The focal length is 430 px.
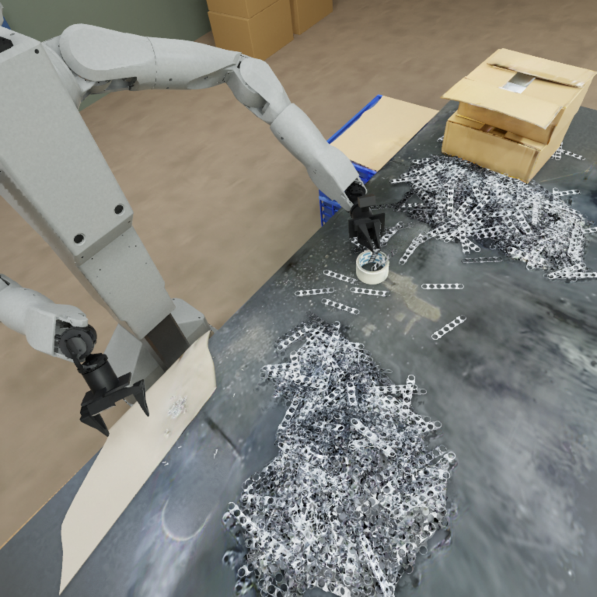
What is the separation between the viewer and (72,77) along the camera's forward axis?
91.9 cm

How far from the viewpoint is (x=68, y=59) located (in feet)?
3.03

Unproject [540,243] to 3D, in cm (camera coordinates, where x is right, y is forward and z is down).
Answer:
(69.4, 123.8, -15.7)

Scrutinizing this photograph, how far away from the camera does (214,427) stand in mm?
1058

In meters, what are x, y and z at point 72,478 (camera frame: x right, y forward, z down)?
(-0.534, 1.022, 0.426)

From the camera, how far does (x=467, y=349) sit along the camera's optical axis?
3.643 feet

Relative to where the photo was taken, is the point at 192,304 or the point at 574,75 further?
the point at 192,304

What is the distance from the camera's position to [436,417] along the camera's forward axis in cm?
101.6

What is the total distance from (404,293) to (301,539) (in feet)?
2.25

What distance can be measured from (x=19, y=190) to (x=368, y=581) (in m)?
1.04

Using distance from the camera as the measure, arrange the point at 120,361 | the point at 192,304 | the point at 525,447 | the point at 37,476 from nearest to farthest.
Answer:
the point at 525,447 < the point at 120,361 < the point at 37,476 < the point at 192,304

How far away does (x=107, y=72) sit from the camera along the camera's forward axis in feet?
3.15

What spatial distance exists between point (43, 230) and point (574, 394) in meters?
1.34

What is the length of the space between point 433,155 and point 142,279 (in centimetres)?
108.3

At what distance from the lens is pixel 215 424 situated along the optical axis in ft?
3.49

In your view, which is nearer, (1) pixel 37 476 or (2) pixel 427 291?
(2) pixel 427 291

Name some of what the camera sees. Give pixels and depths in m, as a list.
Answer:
- brown cardboard box [541,111]: 1.234 m

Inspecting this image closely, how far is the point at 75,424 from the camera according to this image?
2108 millimetres
